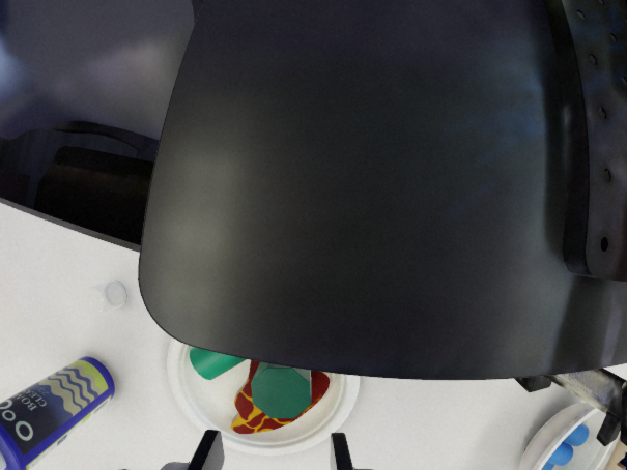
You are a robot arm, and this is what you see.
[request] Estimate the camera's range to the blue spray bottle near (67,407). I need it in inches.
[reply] Estimated at 6.3 inches.
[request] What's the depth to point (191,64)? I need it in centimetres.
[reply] It's about 8.8 centimetres away.
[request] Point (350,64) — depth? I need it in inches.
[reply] About 3.5 inches.
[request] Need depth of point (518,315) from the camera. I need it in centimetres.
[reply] The camera is 9.2 centimetres from point (518,315).
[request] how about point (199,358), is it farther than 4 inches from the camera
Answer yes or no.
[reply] yes
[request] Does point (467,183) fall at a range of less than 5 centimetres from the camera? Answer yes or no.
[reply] no
